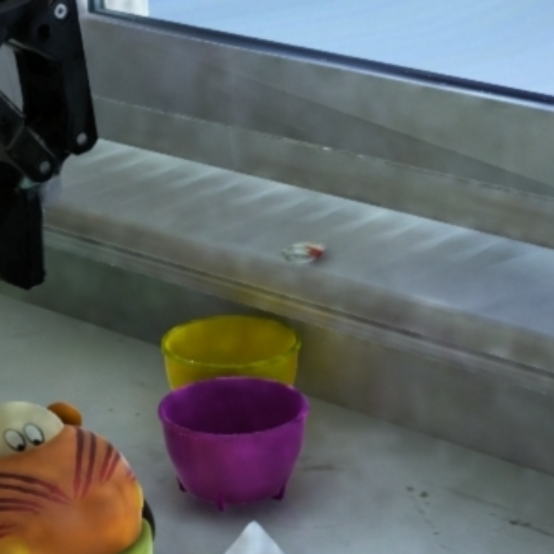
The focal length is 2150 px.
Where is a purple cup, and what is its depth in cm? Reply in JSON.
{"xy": [248, 441], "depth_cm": 81.9}
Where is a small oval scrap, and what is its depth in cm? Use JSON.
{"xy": [307, 252], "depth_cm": 88.6}
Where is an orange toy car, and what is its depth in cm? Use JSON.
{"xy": [52, 510], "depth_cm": 74.1}
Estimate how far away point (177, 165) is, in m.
1.02
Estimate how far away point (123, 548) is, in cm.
75.8
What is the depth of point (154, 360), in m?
0.99
